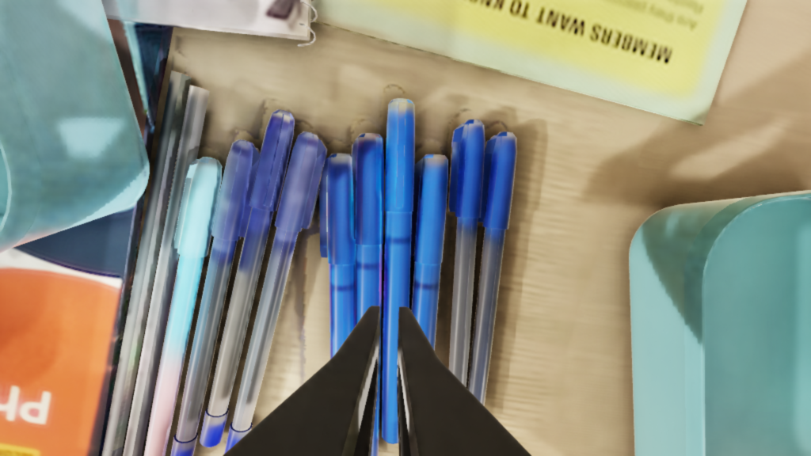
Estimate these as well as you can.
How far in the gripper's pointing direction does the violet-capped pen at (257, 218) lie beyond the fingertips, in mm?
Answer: 50 mm
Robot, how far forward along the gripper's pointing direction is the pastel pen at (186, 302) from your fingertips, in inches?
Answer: 1.4 in
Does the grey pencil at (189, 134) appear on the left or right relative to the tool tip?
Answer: left
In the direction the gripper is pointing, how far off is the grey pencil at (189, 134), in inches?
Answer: 2.5 in
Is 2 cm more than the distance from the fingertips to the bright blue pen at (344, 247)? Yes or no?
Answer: no
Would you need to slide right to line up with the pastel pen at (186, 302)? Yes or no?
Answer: no
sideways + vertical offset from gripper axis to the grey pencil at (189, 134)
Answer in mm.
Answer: 83 mm to the left, 43 mm up
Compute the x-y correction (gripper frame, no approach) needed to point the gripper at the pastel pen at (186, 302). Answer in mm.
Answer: 88 mm to the left, 22 mm down
